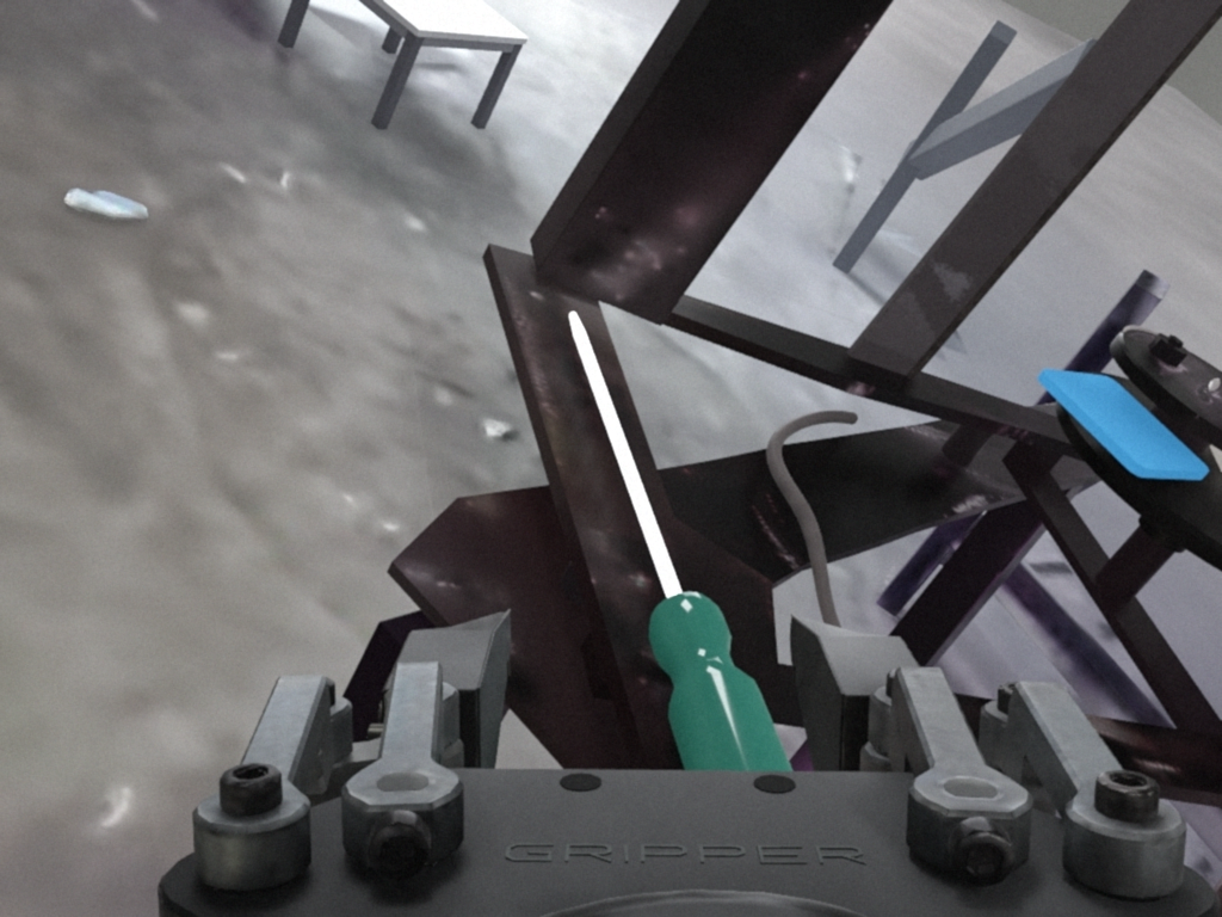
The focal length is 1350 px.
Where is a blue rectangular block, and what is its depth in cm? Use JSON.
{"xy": [1147, 439], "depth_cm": 47.1}
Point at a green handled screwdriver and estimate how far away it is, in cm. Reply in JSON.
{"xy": [727, 720], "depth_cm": 29.5}
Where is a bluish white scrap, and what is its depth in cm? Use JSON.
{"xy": [115, 204], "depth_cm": 143.8}
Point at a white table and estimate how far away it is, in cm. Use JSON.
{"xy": [411, 20], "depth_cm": 184.8}
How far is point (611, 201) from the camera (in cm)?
44.3
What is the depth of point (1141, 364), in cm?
47.8
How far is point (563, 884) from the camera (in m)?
0.119
